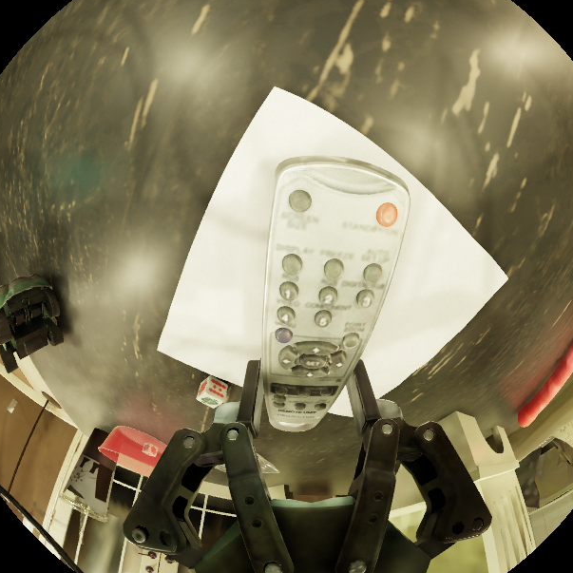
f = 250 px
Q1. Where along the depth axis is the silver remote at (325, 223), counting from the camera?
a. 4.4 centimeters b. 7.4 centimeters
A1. b

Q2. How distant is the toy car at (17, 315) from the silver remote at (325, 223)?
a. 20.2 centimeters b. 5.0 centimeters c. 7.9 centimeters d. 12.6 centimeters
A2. a

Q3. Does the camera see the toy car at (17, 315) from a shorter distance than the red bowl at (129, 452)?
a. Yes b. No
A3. a

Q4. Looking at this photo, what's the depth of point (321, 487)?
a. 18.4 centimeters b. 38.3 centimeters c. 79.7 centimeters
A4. b

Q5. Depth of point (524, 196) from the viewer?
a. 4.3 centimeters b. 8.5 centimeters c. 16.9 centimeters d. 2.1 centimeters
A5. b

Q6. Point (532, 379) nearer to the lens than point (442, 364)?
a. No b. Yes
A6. a

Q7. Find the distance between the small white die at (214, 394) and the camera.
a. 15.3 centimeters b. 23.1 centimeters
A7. a

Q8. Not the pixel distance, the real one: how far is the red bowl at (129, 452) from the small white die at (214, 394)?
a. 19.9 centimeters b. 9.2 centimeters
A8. a

